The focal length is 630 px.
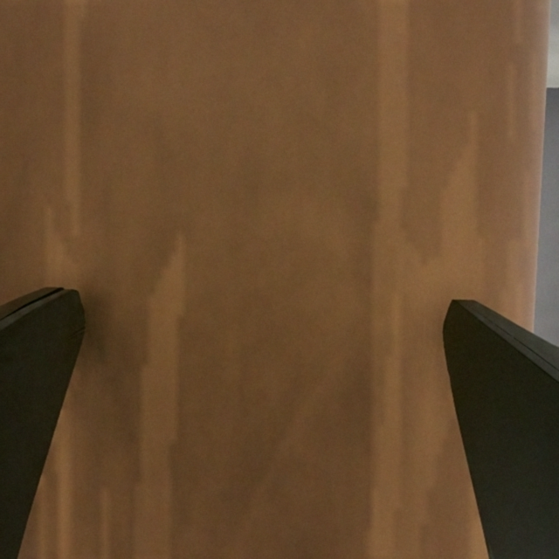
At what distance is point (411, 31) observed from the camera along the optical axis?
15.3 cm

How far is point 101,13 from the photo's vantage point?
149 mm

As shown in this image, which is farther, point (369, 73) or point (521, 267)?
point (521, 267)

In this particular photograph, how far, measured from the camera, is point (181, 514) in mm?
163

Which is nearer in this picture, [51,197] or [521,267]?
[51,197]

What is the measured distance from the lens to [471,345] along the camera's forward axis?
13.5 centimetres

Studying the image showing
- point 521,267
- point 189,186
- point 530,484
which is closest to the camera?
point 530,484

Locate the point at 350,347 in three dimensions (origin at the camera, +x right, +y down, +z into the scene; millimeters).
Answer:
(18, 17, 160)

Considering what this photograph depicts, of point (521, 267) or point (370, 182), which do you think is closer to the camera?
point (370, 182)

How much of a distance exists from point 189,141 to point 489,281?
9.2 centimetres

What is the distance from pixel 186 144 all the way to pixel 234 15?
3.1 cm

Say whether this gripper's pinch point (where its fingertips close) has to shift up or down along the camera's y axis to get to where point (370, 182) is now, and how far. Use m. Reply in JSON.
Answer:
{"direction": "up", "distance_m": 0.026}

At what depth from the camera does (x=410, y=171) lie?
0.520 ft

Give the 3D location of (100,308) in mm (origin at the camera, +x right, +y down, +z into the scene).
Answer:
(-45, 7, 160)

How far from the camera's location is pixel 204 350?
156mm

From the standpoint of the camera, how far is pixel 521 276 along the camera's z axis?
19.5 centimetres

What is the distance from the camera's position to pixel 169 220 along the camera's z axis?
0.152m

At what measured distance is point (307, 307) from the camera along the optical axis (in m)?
0.156

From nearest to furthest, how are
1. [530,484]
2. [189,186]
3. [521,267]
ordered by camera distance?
[530,484] < [189,186] < [521,267]

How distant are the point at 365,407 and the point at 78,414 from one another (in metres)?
0.075

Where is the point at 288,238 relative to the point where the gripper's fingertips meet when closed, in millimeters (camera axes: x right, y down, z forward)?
(6, -12, 8)

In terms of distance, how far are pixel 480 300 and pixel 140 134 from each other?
4.02 inches

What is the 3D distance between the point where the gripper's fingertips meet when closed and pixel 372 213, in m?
0.035

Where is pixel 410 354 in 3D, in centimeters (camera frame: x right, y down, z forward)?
(3.4, 2.0, 16.7)

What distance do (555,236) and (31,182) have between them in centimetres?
74.5

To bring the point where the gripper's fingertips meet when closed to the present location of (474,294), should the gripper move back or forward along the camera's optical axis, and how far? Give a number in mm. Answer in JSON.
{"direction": "forward", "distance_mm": 31}

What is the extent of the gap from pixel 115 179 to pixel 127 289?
27mm
